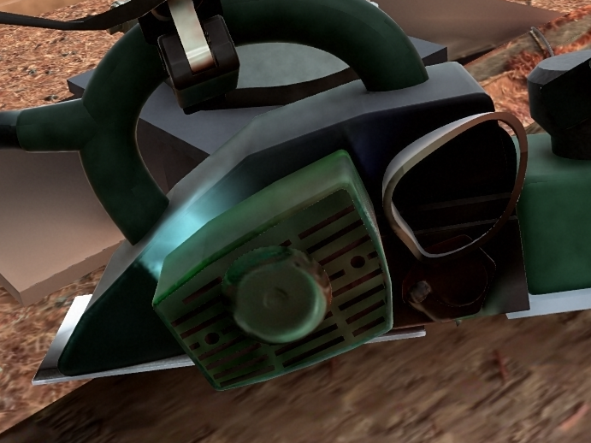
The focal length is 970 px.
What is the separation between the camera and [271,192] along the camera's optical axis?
1.347 ft

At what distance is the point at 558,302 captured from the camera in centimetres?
44.3

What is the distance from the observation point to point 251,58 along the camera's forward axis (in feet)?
2.344

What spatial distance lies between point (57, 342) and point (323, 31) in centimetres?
20.1

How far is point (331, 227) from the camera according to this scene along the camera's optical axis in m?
0.378

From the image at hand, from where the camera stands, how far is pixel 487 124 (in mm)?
415

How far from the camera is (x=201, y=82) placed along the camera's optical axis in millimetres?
373

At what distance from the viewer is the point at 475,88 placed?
16.63 inches

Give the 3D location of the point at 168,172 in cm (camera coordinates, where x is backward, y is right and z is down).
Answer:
(-86.7, -11.4, -4.4)

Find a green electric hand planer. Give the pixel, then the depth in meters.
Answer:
(300, 205), 0.375 meters

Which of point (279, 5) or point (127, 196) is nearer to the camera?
point (279, 5)

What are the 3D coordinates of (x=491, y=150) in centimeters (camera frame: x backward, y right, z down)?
(-41.8, 8.3, -3.0)

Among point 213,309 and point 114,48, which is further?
point 114,48

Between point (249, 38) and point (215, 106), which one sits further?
point (215, 106)

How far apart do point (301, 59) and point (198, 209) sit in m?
0.310

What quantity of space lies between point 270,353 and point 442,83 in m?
0.147

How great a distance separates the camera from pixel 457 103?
413mm
